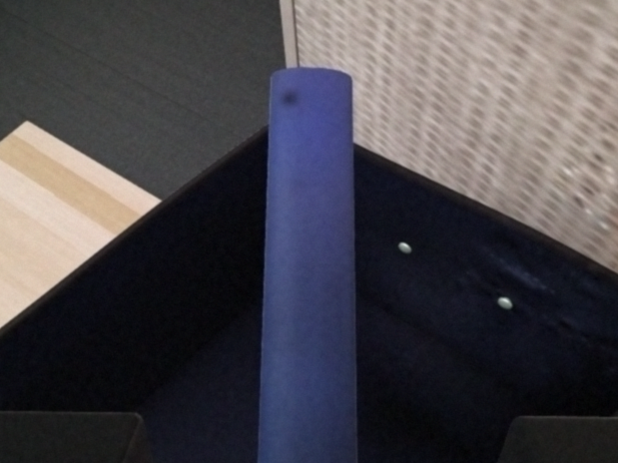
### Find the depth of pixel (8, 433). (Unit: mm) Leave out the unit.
46

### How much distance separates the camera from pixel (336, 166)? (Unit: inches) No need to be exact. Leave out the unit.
6

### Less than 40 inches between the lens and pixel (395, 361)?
yes

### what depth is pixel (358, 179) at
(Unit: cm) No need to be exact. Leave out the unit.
45

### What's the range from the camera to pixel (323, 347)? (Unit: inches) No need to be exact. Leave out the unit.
5

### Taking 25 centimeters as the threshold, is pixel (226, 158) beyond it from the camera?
yes

